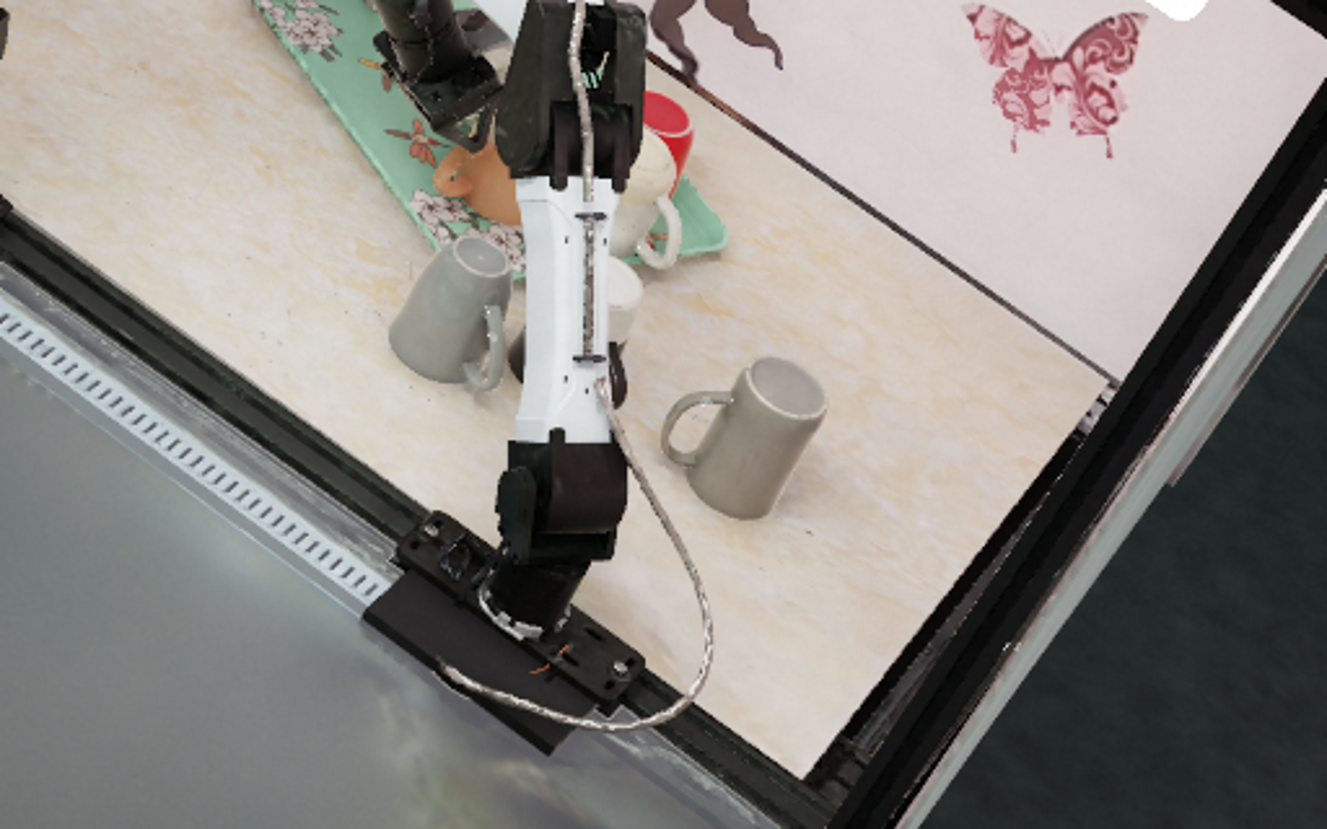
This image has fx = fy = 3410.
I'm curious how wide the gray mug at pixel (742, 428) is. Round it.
0.1m

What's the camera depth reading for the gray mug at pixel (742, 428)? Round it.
2.7m

